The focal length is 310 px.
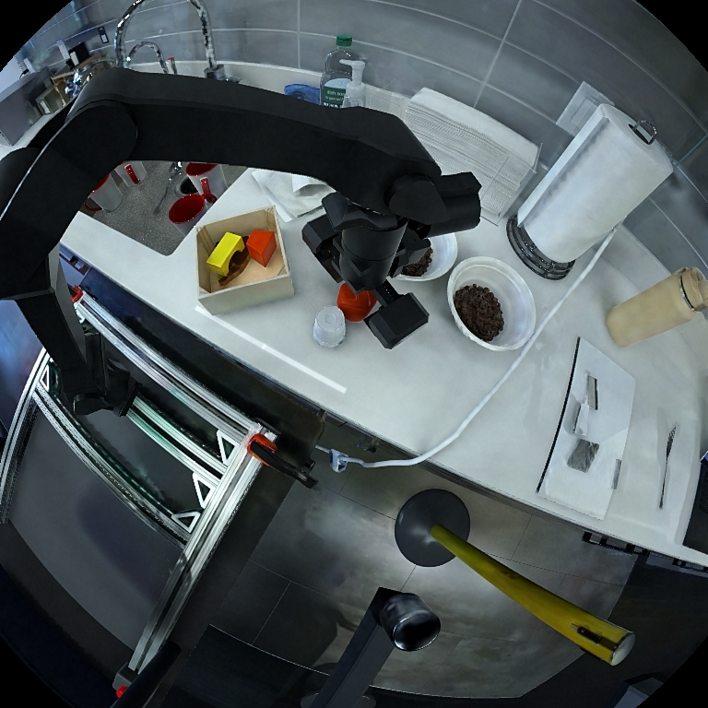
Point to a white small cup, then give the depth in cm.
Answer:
(327, 322), 40.3 cm

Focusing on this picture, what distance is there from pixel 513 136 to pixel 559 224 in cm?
17.5

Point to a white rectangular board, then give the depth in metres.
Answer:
(591, 388), 0.453 metres

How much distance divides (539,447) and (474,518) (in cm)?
98.7

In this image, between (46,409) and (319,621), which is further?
(319,621)

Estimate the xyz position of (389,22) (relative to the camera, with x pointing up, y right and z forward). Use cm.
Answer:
(60.6, 6.5, 33.4)

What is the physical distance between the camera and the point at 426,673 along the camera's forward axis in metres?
0.946

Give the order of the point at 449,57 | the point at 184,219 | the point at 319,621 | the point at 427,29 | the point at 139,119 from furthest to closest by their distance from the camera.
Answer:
1. the point at 319,621
2. the point at 184,219
3. the point at 449,57
4. the point at 427,29
5. the point at 139,119

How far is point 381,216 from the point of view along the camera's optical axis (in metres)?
0.232

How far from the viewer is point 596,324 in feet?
1.651

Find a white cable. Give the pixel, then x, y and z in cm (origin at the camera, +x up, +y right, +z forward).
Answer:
(469, 418), at (-8.6, 15.3, 38.7)

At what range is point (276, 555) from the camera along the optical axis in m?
1.086

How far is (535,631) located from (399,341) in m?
1.948

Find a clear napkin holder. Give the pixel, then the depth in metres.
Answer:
(497, 197), 0.474 metres

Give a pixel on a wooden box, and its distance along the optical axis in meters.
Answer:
(264, 218), 0.445 meters

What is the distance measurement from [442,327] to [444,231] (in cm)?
21.4

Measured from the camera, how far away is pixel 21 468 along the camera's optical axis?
35.6 cm

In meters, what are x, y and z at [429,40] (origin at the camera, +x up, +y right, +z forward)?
(0.565, 0.135, 0.345)

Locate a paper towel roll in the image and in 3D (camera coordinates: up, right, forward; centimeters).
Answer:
(623, 171), at (24.4, 36.2, 25.4)

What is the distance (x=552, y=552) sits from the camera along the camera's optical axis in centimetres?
115.6

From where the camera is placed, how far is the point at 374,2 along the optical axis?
29.9 centimetres

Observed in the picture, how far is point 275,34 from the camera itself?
41.4 centimetres

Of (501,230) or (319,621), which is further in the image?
(319,621)
